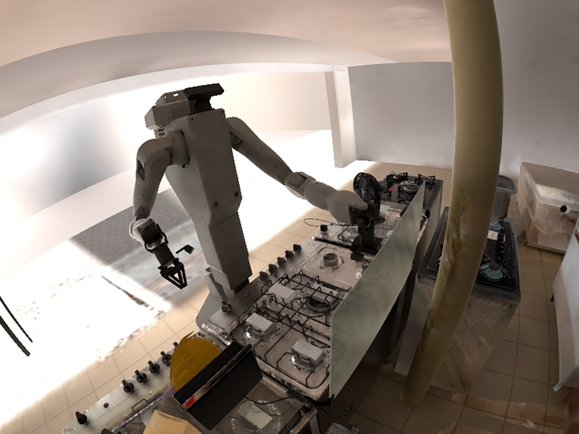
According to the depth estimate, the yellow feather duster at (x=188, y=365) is 0.59 metres from the camera.
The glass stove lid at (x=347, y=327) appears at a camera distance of 0.49 metres.
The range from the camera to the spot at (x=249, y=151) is 1.21 metres.
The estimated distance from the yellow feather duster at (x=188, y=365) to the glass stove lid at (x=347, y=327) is 0.43 metres.
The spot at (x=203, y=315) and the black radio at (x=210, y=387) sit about 1.22 metres from each other.
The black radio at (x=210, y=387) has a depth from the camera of 0.49 metres.
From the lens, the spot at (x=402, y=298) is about 1.21 metres away.
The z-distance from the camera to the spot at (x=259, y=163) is 1.23 metres.
